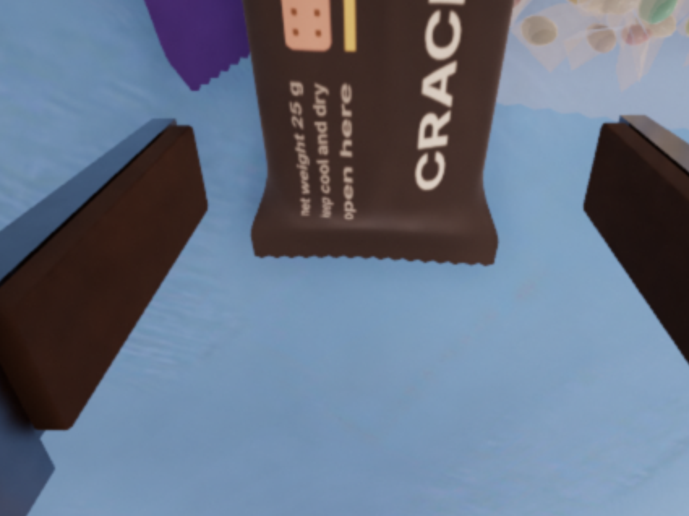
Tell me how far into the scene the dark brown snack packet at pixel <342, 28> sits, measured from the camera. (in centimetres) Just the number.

7

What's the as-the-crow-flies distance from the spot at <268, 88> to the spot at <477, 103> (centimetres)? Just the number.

3

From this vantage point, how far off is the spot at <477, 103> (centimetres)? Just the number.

8

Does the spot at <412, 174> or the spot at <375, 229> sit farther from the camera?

spot at <375, 229>

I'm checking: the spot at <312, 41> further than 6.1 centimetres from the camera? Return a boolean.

true

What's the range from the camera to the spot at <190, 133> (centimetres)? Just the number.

8

